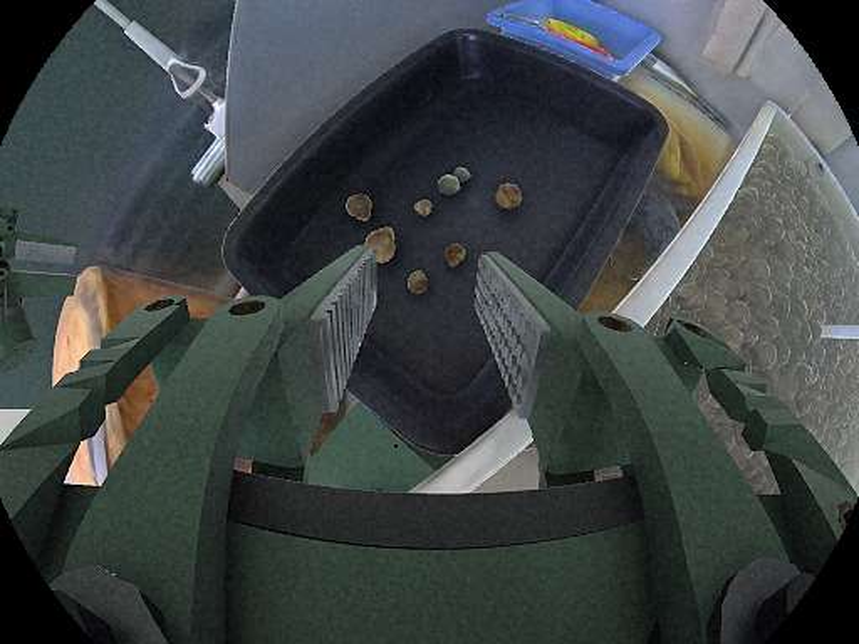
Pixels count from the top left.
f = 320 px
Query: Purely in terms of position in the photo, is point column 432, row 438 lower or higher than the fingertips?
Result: lower
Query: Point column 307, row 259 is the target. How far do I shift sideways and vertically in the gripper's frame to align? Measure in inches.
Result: left by 4.0 inches, down by 0.8 inches
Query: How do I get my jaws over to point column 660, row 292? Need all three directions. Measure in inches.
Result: right by 4.6 inches, down by 0.2 inches, forward by 0.3 inches
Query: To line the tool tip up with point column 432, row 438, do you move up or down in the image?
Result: down
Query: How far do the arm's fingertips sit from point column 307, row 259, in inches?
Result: 7.1 inches
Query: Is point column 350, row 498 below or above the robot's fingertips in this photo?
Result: below
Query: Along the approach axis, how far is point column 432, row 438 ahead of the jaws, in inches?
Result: 0.4 inches
